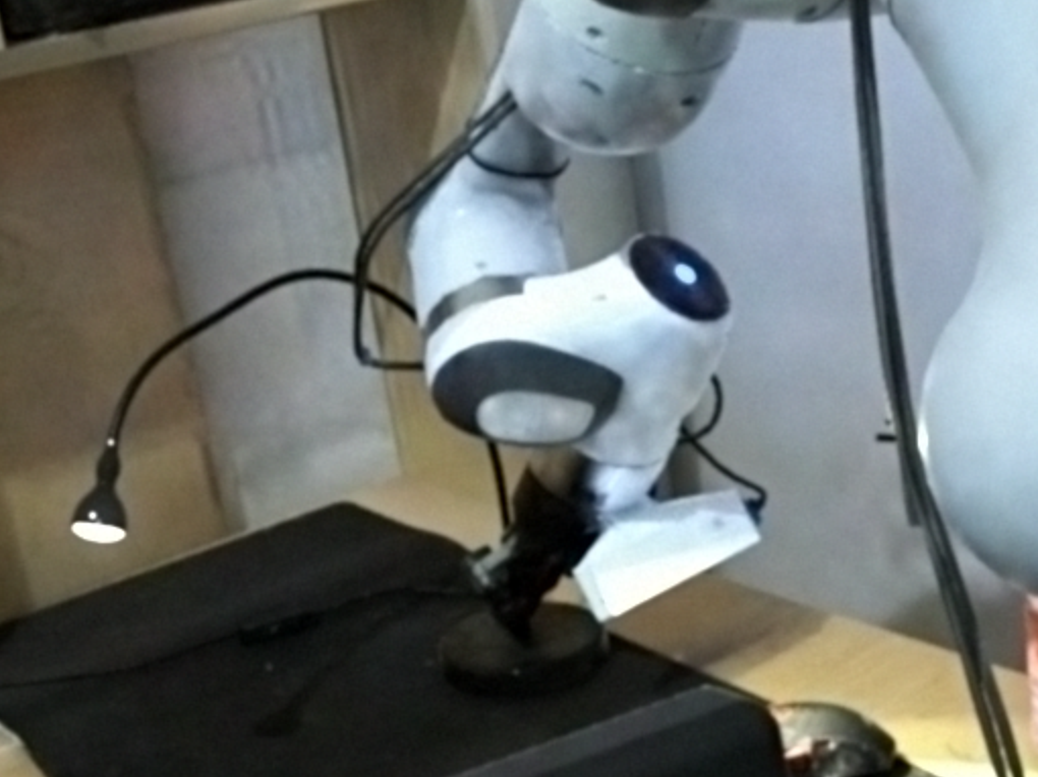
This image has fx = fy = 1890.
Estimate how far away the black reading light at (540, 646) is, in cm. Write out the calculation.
Real span ~ 11.9 cm
Endpoints: (442, 666), (606, 633)
Span in the image = sqrt((606 - 442)**2 + (666 - 633)**2) = 167 px
Distance from the camera = focal length * real span / span in the image = 1890 * 11.9 / 167 = 134.7 cm
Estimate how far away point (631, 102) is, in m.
0.927
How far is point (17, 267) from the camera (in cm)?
153.5
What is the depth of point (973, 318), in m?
0.567
